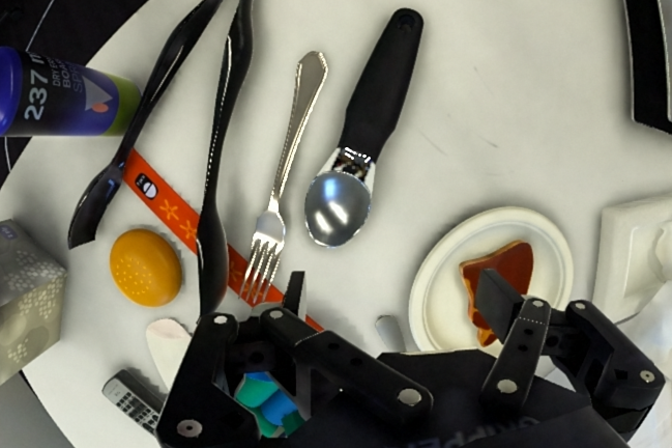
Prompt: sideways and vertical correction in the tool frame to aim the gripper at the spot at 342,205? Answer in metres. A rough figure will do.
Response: left by 0.02, then up by 0.02

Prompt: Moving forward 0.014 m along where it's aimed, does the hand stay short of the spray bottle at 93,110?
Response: yes

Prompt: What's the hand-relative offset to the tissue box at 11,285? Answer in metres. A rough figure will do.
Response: left by 0.32, then down by 0.05, then forward by 0.02

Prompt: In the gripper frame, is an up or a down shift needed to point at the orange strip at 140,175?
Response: up

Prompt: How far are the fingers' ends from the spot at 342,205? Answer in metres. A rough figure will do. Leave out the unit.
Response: 0.08

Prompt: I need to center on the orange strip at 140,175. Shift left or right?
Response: left

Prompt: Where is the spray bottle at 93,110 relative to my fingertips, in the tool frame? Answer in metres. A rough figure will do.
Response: left by 0.19, then up by 0.09, then forward by 0.03

